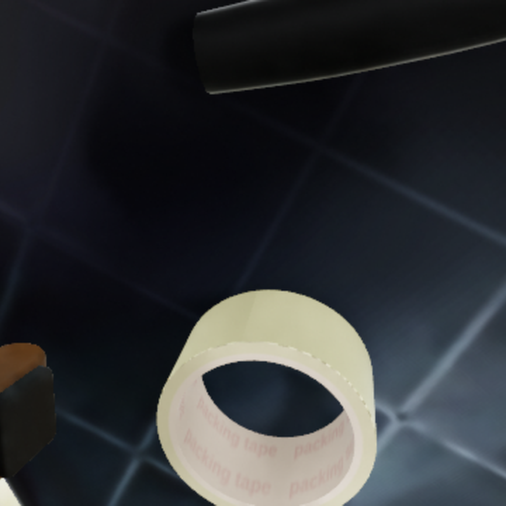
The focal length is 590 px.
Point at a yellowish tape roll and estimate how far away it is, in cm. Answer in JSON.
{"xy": [221, 464], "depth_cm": 28.3}
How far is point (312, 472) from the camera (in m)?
0.276
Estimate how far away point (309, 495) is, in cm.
26.4
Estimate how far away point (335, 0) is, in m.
0.199
